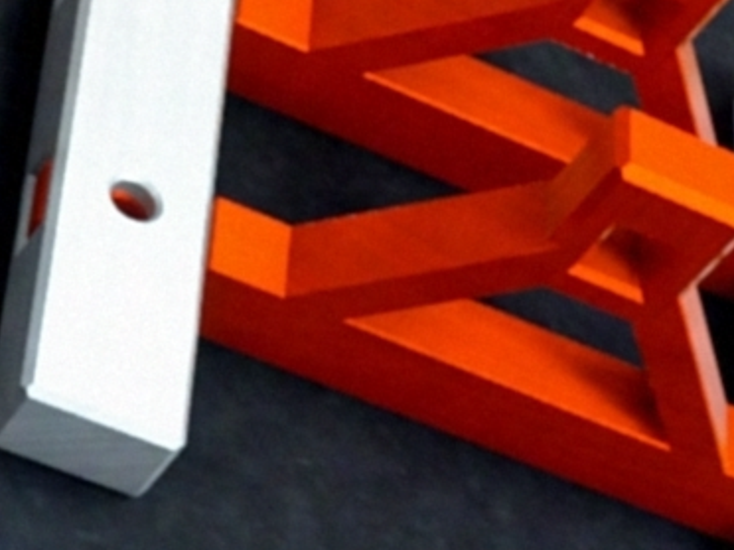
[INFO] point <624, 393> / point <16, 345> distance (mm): 73
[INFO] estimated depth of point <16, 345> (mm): 347
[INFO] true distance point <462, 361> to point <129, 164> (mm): 42
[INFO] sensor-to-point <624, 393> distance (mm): 382
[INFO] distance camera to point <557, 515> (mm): 382
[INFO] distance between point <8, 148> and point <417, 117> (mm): 50
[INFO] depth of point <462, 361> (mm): 372
